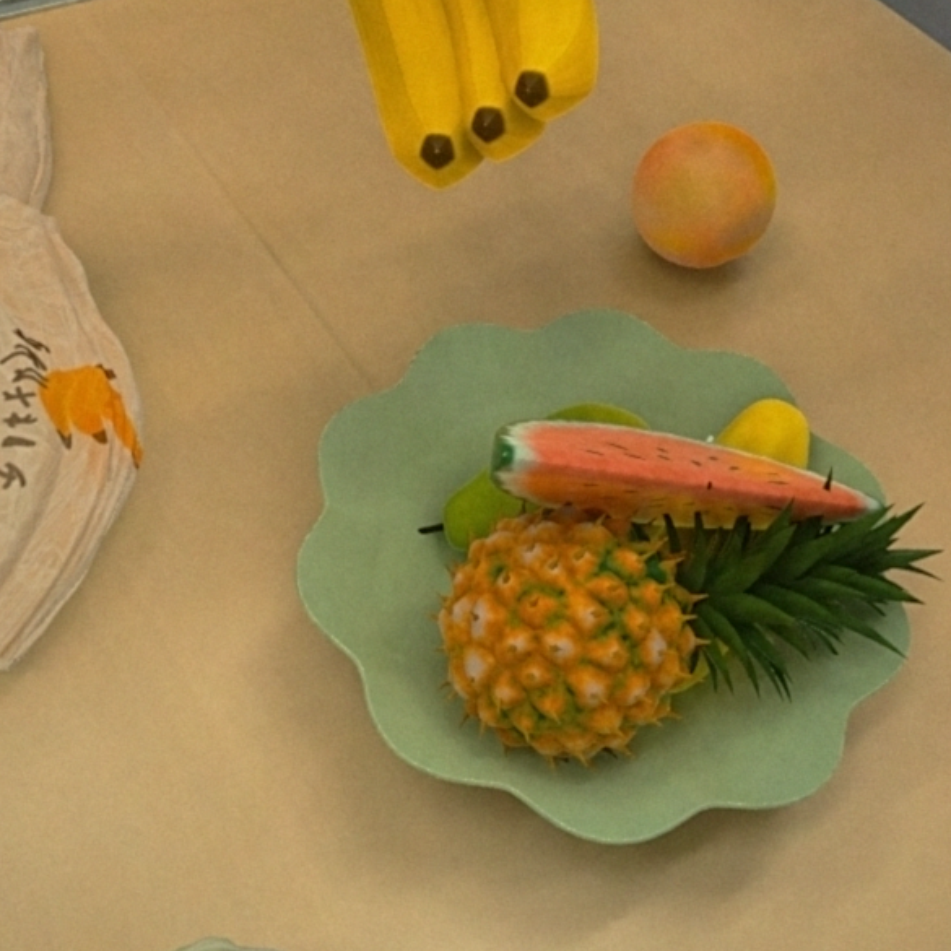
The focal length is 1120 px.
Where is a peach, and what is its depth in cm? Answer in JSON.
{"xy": [709, 178], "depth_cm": 56.5}
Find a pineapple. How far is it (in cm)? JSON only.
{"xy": [516, 629], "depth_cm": 37.5}
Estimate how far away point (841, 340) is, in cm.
60.2
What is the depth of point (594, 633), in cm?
37.2
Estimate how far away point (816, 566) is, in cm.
40.6
